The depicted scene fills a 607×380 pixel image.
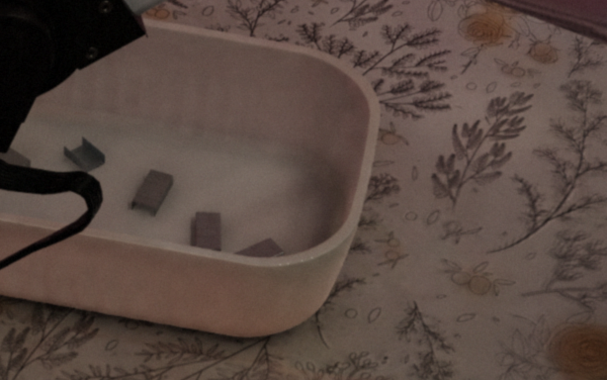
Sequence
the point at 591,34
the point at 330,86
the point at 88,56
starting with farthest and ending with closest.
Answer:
1. the point at 591,34
2. the point at 330,86
3. the point at 88,56

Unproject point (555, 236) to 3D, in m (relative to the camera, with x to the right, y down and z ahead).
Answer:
(0.131, 0.024, 0.938)

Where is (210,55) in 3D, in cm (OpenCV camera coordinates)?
(-4.8, -6.9, 93.6)

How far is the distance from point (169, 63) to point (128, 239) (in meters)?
0.160

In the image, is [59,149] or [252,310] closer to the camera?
[252,310]

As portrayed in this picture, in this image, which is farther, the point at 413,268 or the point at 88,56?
the point at 413,268

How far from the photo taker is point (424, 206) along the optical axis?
3.105 ft

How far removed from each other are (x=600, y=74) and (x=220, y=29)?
8.68 inches

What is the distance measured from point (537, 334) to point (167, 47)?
0.241 m

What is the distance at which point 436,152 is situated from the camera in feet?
3.212

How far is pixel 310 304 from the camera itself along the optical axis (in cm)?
85.0

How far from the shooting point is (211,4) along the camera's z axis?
1.060 m

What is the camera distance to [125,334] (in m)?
0.860

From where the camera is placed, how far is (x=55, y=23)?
1.775 ft

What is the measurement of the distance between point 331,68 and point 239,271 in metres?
0.154

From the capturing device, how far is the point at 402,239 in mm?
926

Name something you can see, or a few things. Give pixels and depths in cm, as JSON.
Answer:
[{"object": "grey staples", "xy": [157, 186], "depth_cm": 92.6}]

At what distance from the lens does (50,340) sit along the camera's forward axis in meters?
0.853
